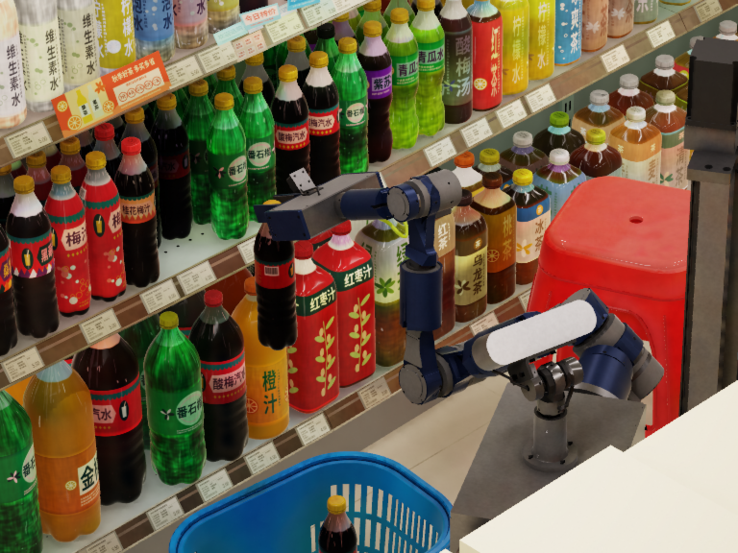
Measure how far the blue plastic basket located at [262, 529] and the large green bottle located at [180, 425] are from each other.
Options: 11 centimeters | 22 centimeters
22 centimeters
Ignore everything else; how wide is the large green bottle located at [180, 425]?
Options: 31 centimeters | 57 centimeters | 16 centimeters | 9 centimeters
9 centimeters
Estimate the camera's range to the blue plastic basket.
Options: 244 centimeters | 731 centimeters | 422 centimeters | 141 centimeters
422 centimeters
